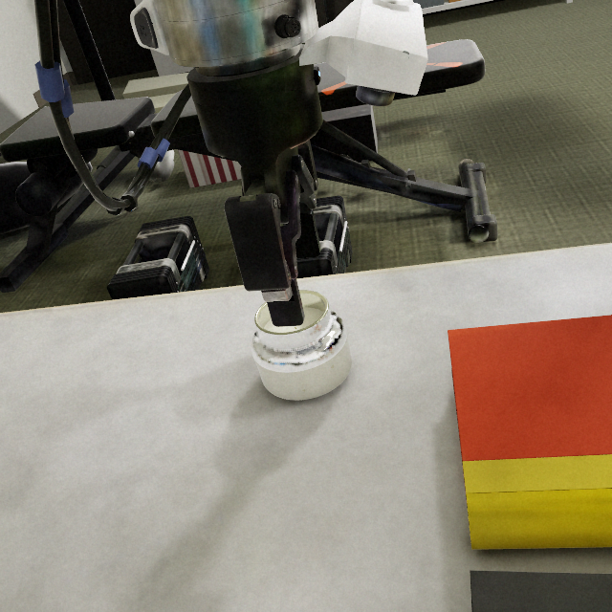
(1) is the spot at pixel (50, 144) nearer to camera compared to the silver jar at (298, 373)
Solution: No.
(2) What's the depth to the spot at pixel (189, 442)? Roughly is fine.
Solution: Around 49 cm.
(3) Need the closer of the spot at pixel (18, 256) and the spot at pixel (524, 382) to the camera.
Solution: The spot at pixel (524, 382).
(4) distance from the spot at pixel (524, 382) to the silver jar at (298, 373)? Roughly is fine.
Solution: Around 17 cm.
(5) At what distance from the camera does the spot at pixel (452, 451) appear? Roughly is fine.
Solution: Around 43 cm.
